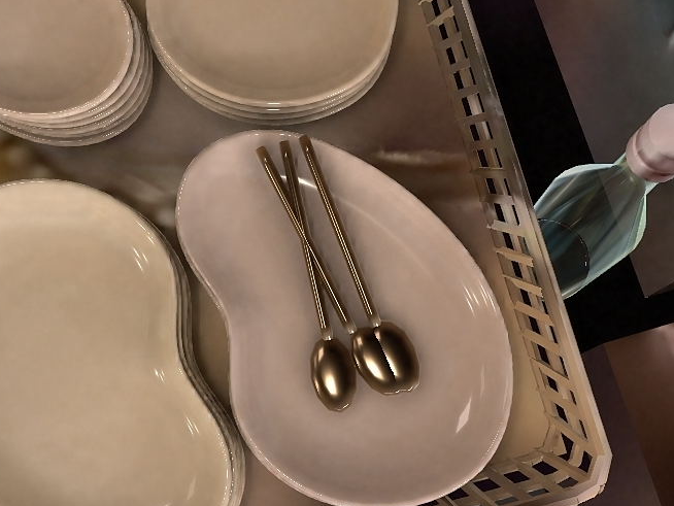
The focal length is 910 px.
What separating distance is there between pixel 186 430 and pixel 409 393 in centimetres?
10.6

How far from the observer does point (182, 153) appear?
1.635 ft

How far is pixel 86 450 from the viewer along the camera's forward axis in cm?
42.3

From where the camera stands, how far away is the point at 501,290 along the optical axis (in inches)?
18.91

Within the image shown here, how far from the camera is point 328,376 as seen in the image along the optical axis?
1.389ft

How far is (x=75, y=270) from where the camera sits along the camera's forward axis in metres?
0.442

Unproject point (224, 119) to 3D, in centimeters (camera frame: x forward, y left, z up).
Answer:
(50.3, 6.2, 7.4)

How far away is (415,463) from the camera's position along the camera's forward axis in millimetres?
417

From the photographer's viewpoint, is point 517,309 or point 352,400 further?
point 517,309

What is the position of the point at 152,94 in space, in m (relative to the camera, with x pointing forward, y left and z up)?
(0.506, 0.103, 0.088)

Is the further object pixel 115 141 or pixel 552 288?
pixel 115 141

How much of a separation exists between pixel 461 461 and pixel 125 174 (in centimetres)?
23.6

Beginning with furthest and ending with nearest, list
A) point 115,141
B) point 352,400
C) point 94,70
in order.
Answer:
point 115,141 > point 94,70 > point 352,400

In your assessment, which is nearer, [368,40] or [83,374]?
[83,374]

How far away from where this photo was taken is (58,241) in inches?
17.47

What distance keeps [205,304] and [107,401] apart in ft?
0.252

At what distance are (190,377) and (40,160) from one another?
16.1cm

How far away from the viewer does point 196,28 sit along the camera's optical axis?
0.480 m

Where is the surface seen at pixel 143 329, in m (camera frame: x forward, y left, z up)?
(0.434, 0.092, -0.037)

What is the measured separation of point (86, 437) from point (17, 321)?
0.066 m

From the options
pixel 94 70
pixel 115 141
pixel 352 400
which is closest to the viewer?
pixel 352 400

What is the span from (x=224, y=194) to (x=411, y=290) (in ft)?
0.339

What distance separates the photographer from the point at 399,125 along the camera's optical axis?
502 mm
